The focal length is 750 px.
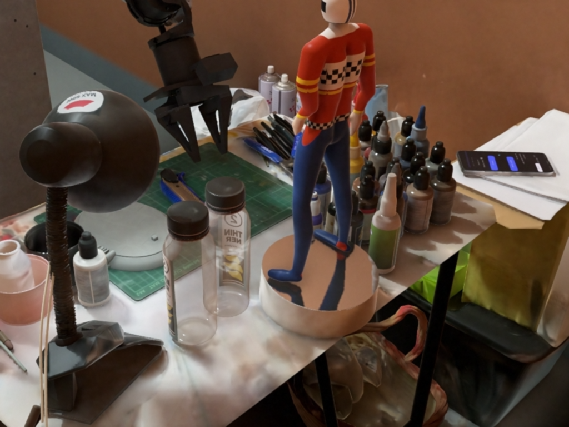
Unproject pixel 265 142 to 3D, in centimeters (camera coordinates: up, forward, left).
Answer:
(10.6, 111.2, 2.9)

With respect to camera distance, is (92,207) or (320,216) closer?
(92,207)

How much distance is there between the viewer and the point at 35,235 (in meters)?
0.84

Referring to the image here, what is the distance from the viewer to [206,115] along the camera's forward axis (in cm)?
101.2

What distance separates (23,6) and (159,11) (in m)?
0.28

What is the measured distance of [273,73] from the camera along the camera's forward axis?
209.6 cm

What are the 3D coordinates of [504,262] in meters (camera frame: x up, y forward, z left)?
(-0.092, 1.417, -0.418)

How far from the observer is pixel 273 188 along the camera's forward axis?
1.02 metres

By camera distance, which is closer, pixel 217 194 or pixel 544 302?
pixel 217 194

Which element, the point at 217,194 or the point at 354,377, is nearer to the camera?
the point at 217,194

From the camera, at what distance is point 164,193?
987 millimetres

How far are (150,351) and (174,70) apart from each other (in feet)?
1.24

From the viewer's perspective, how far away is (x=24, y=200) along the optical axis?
1243 millimetres

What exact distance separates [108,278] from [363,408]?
95.7 centimetres

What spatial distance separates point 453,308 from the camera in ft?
4.89

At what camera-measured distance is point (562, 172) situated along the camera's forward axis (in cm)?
134.3

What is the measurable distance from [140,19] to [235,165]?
0.24 meters
